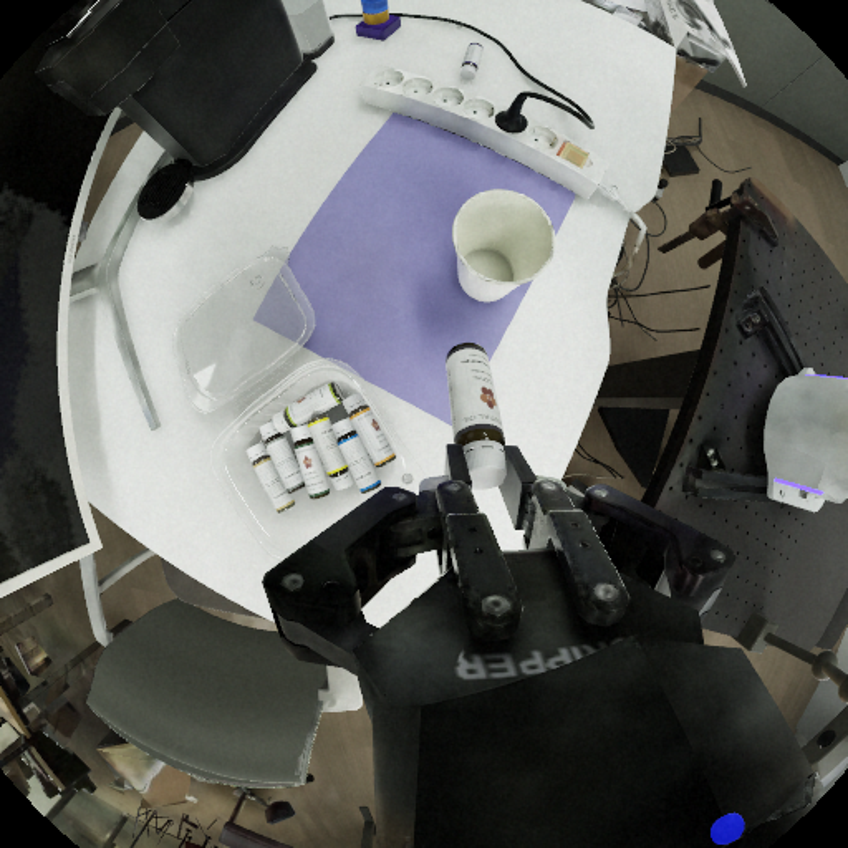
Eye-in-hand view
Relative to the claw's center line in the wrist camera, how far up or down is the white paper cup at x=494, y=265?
0.11 m up relative to the gripper axis.

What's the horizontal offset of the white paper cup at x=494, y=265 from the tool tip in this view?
0.05 m right, more or less.

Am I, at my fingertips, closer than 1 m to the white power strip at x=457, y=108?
Yes.

